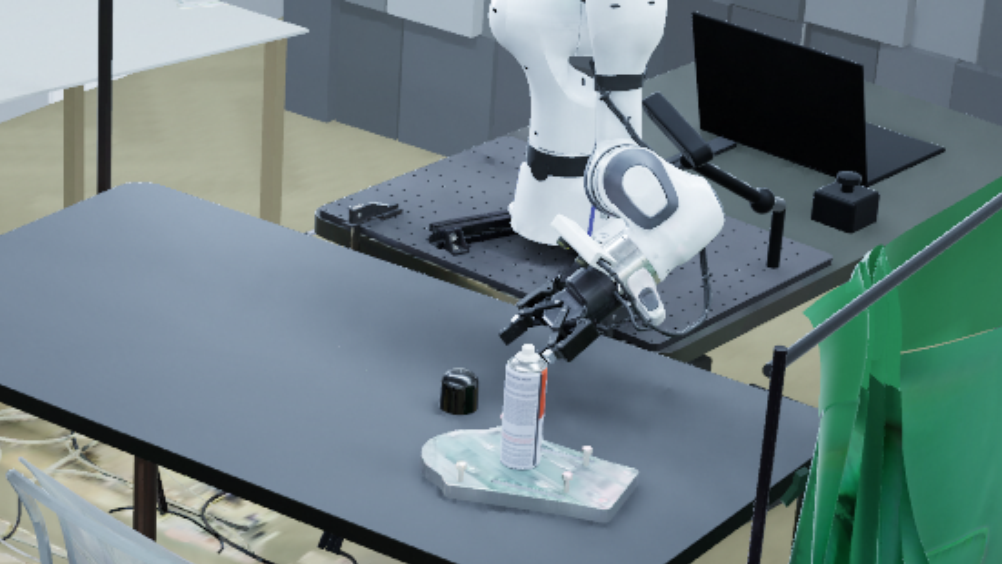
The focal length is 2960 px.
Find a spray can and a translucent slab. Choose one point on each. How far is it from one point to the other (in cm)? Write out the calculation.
Spray can: at (519, 452), depth ≈ 381.2 cm
Translucent slab: at (450, 468), depth ≈ 382.2 cm
Difference across the image ≈ 9.2 cm
Depth difference = 382.2 − 381.2 = 1.0 cm
Distance = √(difference across the image² + depth difference²) = √(9.2² + 1.0²) = 9.3 cm
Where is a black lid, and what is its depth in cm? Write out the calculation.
Pixel: (464, 381)
Edges: (458, 367), (458, 414)
Apparent span = 414 − 367 = 47 px
Actual span ≈ 6.3 cm
Distance from the camera = focal length × actual span / apparent span = 2960 × 6.3 / 47 = 396.8 cm
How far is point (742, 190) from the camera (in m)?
4.323
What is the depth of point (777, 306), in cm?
445.7
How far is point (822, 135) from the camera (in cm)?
486.9
